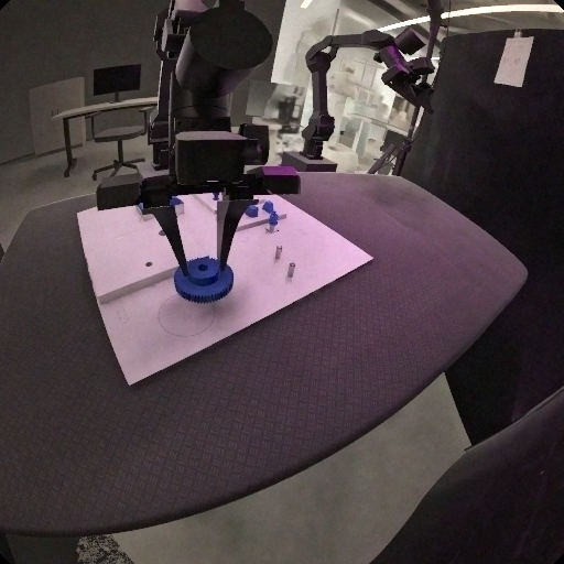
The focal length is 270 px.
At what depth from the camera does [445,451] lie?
0.844m

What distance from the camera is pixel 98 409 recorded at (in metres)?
0.182

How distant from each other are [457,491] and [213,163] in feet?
3.290

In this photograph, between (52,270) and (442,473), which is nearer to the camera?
(52,270)

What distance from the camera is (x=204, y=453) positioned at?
0.180 metres

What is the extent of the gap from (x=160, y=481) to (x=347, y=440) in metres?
0.163

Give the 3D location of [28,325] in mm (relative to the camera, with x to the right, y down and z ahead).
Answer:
(-303, 52, 217)

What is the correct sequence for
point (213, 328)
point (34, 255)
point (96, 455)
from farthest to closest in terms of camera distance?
1. point (34, 255)
2. point (213, 328)
3. point (96, 455)

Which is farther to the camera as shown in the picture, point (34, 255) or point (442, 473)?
point (442, 473)

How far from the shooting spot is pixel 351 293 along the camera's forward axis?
0.356m

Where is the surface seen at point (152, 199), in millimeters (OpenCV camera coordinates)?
(-109, -69, 203)

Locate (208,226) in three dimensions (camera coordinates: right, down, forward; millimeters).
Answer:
(-116, -88, 412)

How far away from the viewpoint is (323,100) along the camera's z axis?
0.733 m

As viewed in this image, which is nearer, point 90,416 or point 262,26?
point 262,26

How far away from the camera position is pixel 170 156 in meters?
0.188

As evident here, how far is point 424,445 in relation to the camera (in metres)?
0.867

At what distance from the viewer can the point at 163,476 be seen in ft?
0.515

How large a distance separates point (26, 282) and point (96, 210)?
196 millimetres

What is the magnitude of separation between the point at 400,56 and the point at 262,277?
658 mm

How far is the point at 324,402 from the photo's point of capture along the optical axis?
233 millimetres

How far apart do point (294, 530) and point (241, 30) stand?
1.073 metres

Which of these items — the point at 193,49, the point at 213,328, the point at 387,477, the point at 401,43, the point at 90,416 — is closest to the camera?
the point at 193,49

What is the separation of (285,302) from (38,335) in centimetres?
30.2
